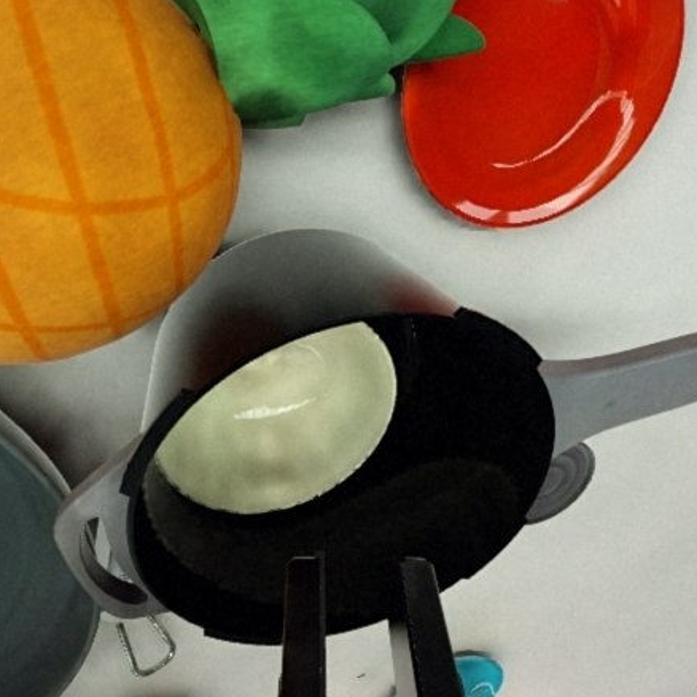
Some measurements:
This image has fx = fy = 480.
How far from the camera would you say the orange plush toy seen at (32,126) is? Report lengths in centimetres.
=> 7.3 cm
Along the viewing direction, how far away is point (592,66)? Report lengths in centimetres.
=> 17.8 cm
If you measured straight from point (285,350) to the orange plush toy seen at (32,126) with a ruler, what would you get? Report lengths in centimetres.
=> 12.1 cm
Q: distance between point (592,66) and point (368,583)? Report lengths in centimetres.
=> 19.9 cm
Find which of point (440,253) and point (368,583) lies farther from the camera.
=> point (440,253)
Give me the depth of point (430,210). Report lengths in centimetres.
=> 18.8 cm
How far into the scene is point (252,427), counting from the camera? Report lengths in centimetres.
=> 19.0 cm
